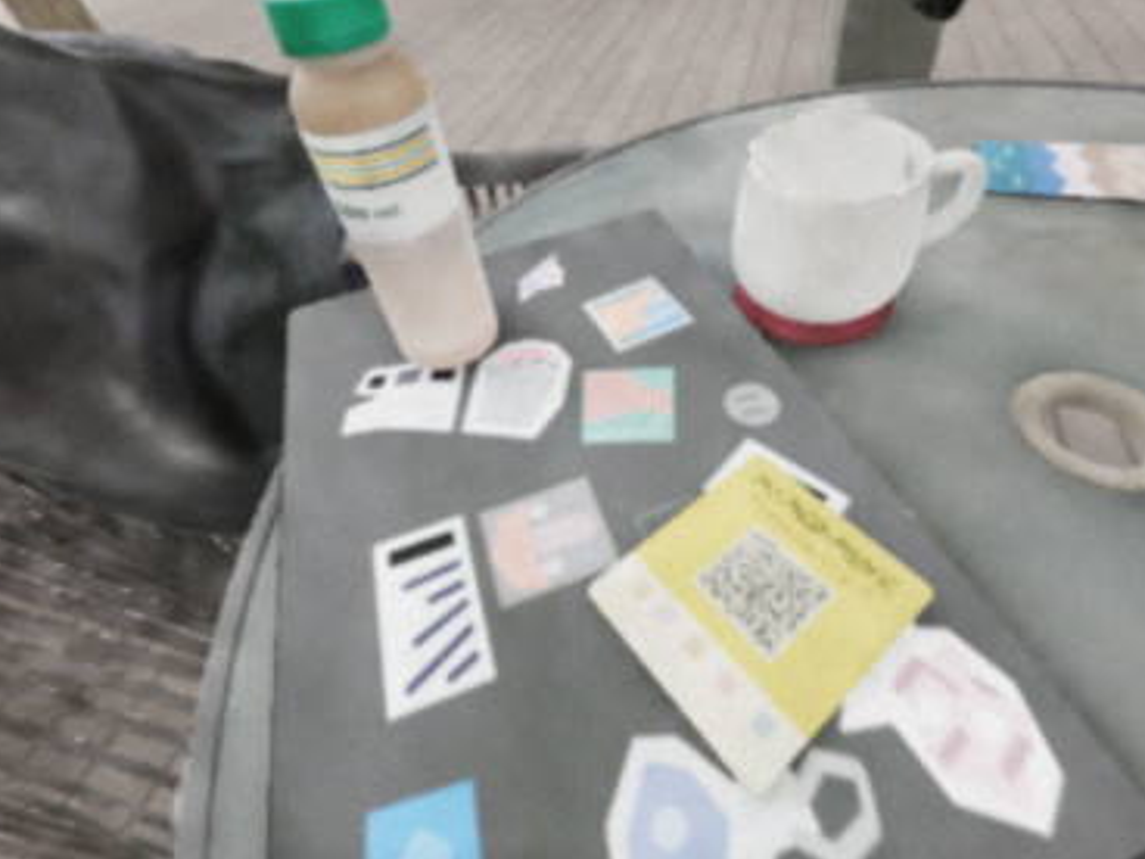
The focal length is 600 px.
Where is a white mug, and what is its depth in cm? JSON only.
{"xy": [863, 222], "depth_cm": 27.1}
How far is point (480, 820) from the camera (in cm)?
17.6
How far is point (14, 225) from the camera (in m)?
0.343
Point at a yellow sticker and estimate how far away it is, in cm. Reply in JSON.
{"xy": [763, 583], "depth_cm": 21.5}
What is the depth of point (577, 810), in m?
0.176
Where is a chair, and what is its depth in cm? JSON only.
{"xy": [119, 561], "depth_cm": 51.4}
